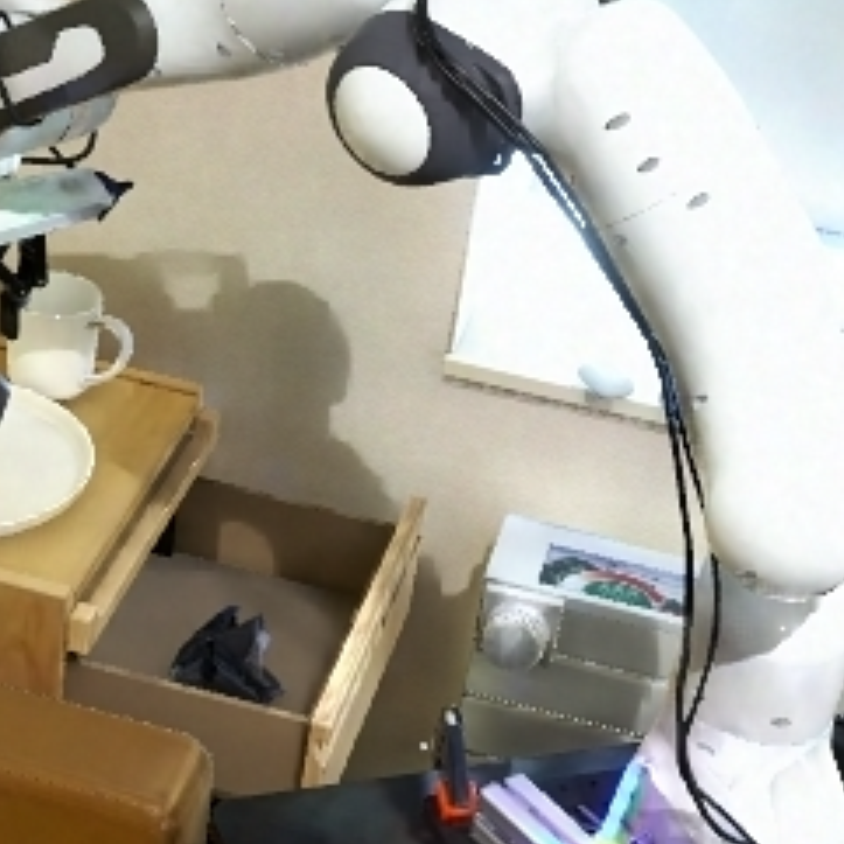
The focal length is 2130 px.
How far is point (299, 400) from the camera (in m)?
2.19
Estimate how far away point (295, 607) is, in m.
2.11
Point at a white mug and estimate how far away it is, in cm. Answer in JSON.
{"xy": [64, 306], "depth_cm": 206.0}
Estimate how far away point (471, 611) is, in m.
2.28
